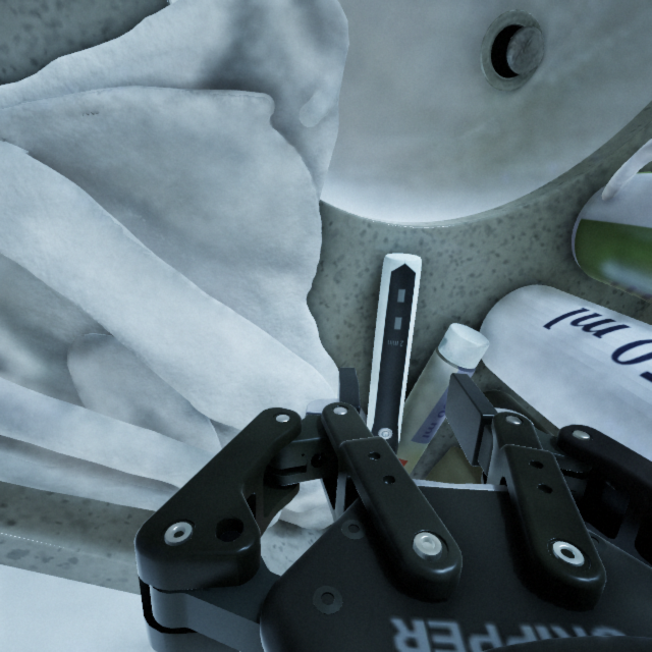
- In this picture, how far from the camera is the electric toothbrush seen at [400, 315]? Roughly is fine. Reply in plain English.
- In this image, the depth of the electric toothbrush seen at [400, 315] is roughly 24cm.
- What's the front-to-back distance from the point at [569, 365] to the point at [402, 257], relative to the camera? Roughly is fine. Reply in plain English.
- From the camera, the point at [402, 257] is more distant than the point at [569, 365] by 4cm.
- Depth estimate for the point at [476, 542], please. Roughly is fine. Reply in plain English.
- The point at [476, 542] has a depth from the camera of 8cm.
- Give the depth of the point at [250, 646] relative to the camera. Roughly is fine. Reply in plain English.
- The distance between the camera and the point at [250, 646] comes out to 7cm.
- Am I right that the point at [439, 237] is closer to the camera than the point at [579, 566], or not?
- no
